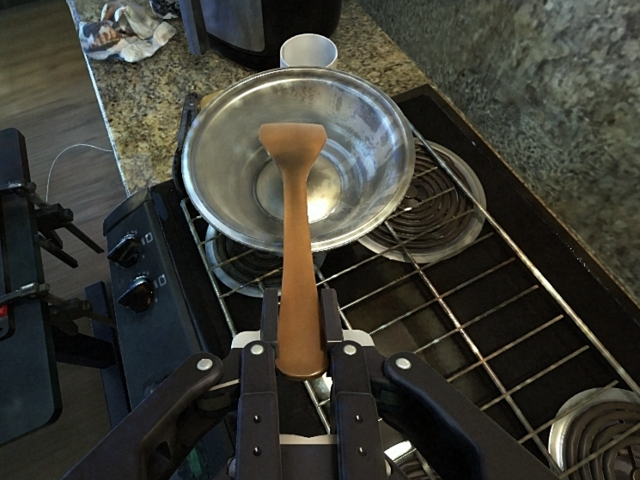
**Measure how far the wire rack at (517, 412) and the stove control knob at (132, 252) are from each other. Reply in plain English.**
The 3D distance between the wire rack at (517, 412) and the stove control knob at (132, 252) comes to 546 millimeters.

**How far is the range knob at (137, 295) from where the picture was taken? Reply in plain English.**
Along the camera's viewing axis, the range knob at (137, 295) is 451 millimeters out.

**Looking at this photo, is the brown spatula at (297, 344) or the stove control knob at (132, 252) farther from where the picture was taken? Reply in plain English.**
Given the brown spatula at (297, 344) and the stove control knob at (132, 252), the farther one from the lens is the stove control knob.

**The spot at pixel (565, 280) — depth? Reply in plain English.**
The camera sees the spot at pixel (565, 280) at a depth of 497 millimeters.

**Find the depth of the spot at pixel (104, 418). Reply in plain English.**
The camera sees the spot at pixel (104, 418) at a depth of 1117 millimeters.

